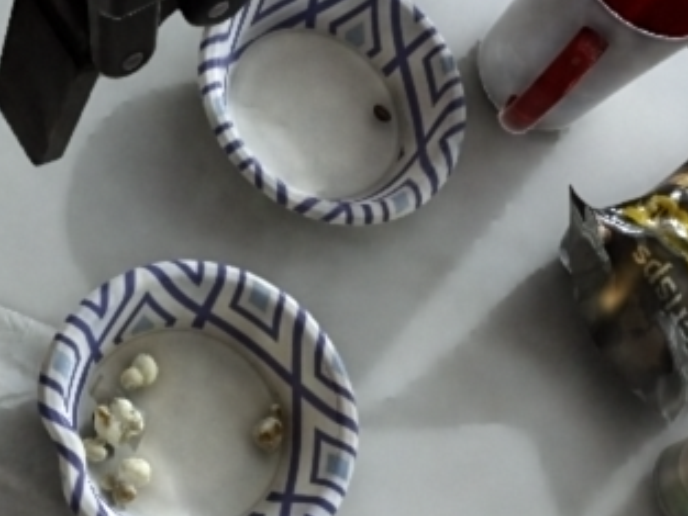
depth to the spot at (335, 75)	61 centimeters
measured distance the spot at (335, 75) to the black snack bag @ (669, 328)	23 centimeters
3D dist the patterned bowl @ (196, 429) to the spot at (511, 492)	17 centimeters
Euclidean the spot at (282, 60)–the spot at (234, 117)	5 centimeters
